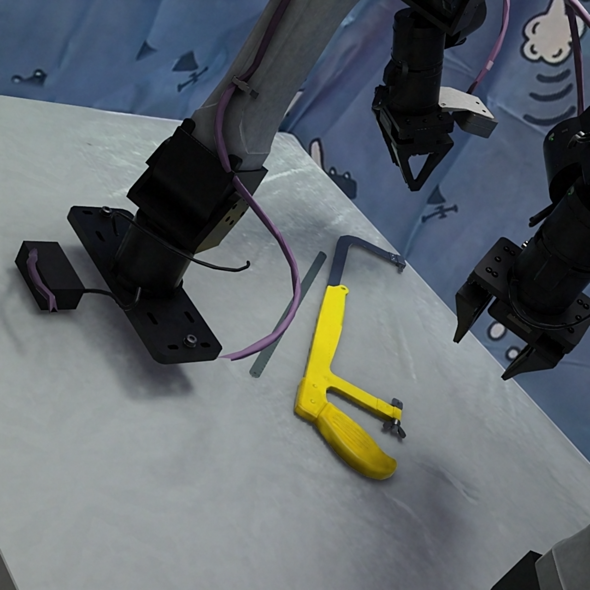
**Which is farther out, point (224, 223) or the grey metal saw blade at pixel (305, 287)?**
The grey metal saw blade at pixel (305, 287) is farther.

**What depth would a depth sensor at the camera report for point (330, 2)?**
0.664m or so.

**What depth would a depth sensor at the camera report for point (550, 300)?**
About 0.691m from the camera.

